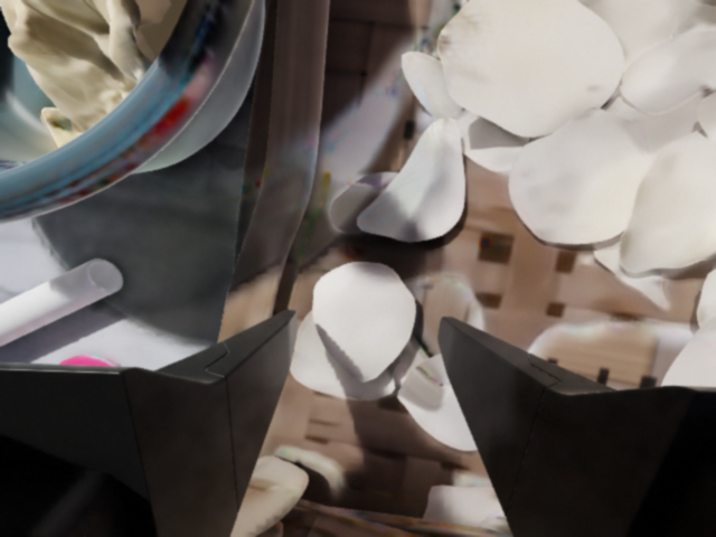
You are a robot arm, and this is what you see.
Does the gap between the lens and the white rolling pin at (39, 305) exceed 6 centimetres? Yes.
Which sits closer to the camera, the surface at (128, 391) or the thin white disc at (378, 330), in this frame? surface at (128, 391)
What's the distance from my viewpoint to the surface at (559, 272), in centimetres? 12.4
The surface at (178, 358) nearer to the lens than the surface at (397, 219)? No.
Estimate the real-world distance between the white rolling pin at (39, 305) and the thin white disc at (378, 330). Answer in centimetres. 17.6
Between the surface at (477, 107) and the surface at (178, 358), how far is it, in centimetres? 19.8
